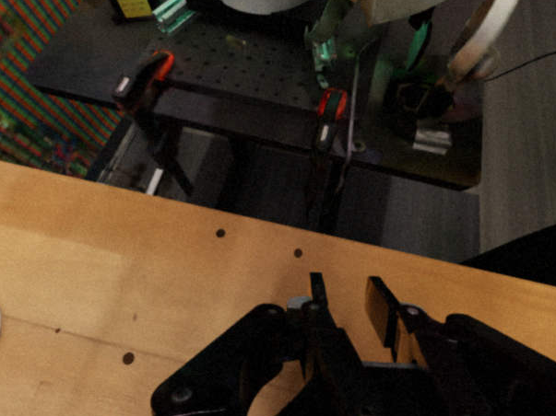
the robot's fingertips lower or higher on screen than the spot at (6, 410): higher
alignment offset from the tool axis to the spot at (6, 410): left 25.8 centimetres / down 11.9 centimetres
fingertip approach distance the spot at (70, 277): 8.9 centimetres
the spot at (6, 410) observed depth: 22.3 centimetres
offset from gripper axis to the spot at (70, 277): left 23.8 centimetres / down 3.1 centimetres
